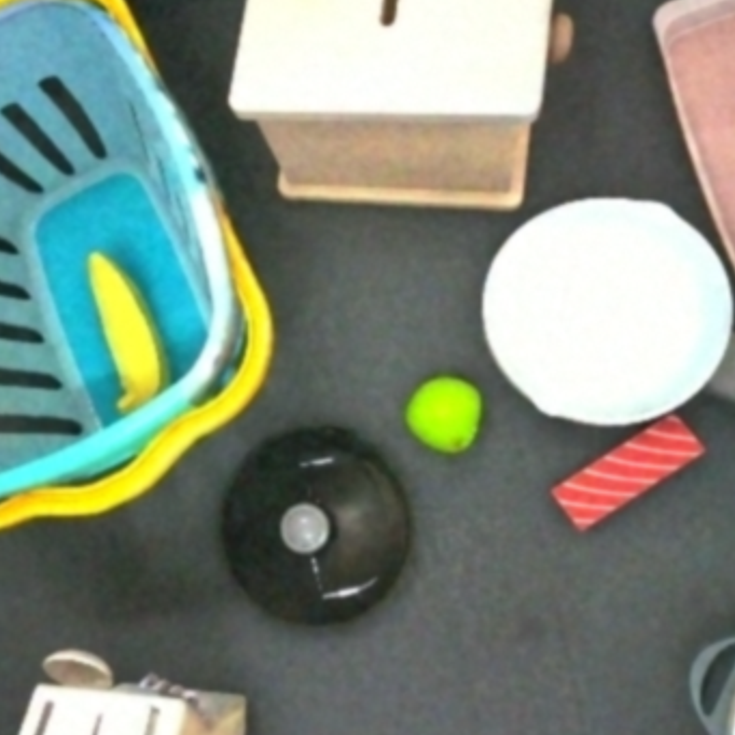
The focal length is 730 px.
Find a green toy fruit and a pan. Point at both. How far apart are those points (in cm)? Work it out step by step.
Green toy fruit: at (445, 414), depth ≈ 37.9 cm
Pan: at (585, 356), depth ≈ 40.5 cm
Offset across the image ≈ 8.8 cm
Depth offset = 40.5 - 37.9 = 2.6 cm
Straight-line distance = √(offset across the image² + depth offset²) = √(8.8² + 2.6²) = 9.2 cm
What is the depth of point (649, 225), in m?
0.394
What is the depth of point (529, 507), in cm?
39.9
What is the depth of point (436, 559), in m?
0.404
